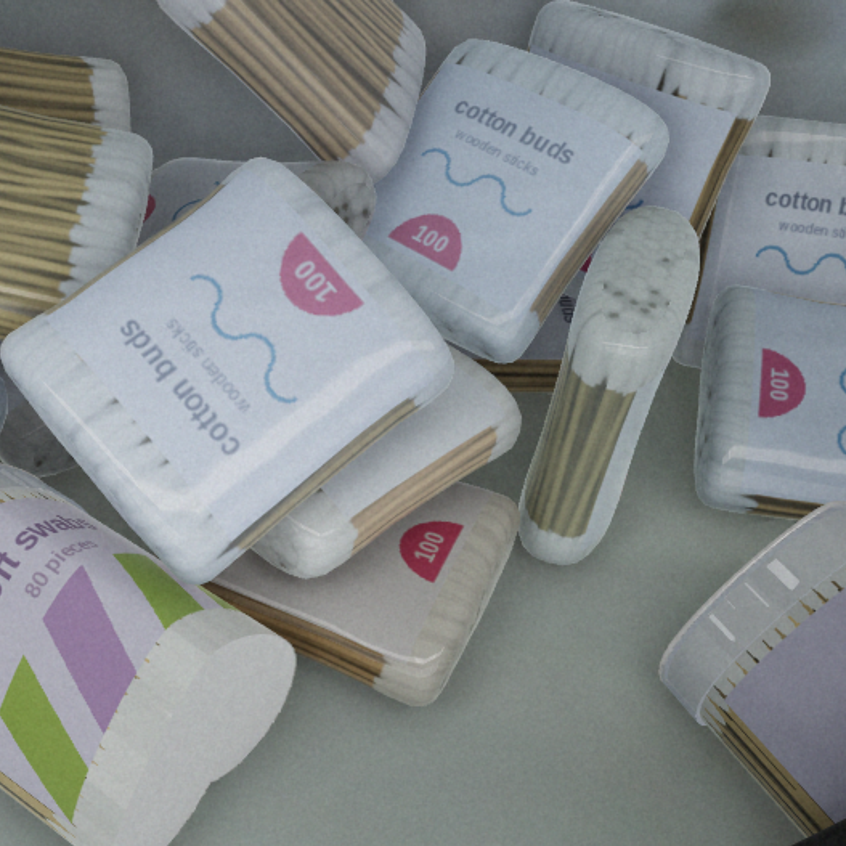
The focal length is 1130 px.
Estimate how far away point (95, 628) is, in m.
0.216
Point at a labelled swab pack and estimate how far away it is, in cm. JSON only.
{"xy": [150, 386], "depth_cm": 22.5}
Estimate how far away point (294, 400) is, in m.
0.227
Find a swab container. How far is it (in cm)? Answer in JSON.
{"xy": [156, 700], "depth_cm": 20.8}
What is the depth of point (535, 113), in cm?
28.9
